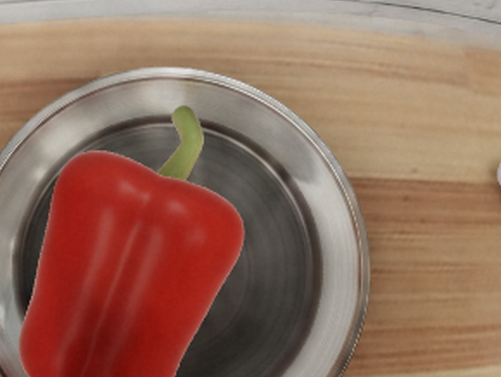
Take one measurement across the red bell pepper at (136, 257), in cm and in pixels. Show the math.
Real size ~ 4.0 cm
Edge pixels: (48, 214), (215, 297)
Size in pixels = sqrt((215 - 48)**2 + (297 - 214)**2) = 186 px
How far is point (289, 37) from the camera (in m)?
0.154
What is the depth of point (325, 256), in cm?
14.5
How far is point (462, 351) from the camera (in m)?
0.153
